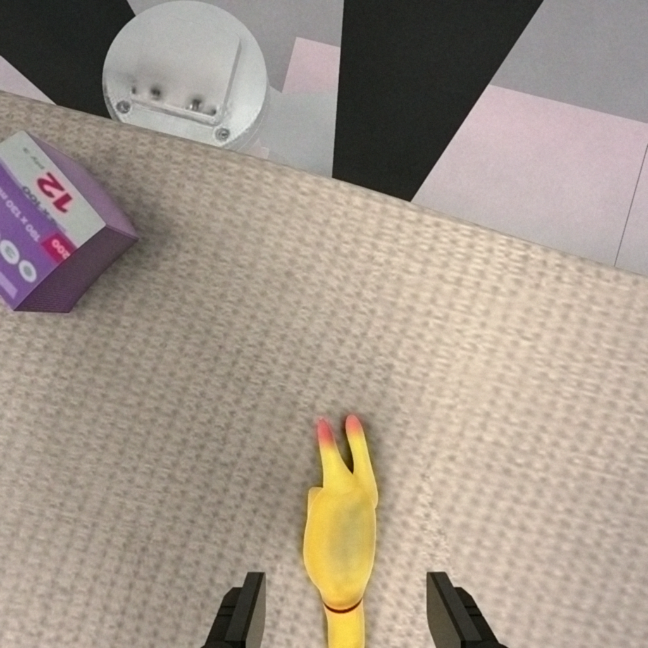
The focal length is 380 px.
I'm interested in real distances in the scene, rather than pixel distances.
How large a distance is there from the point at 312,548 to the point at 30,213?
22.7 centimetres

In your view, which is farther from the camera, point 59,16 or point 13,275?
point 59,16

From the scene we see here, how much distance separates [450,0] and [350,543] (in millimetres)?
370

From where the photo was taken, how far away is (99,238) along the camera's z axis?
20.2 centimetres

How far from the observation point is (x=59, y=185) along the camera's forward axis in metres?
0.198

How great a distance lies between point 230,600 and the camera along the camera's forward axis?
0.138m

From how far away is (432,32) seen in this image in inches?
12.26

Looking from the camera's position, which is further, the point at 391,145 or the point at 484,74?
the point at 391,145

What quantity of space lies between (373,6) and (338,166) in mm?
291

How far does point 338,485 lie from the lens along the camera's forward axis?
0.207 metres

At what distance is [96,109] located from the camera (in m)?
0.640

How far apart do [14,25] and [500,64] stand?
567 mm

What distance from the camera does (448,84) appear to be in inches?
14.25

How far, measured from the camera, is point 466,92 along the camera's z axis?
36.5cm

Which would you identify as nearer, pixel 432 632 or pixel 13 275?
pixel 432 632

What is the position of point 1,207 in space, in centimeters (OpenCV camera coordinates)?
(-16.5, -5.9, 19.5)

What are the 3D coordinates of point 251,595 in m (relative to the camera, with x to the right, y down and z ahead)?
(-0.026, 0.096, 0.135)
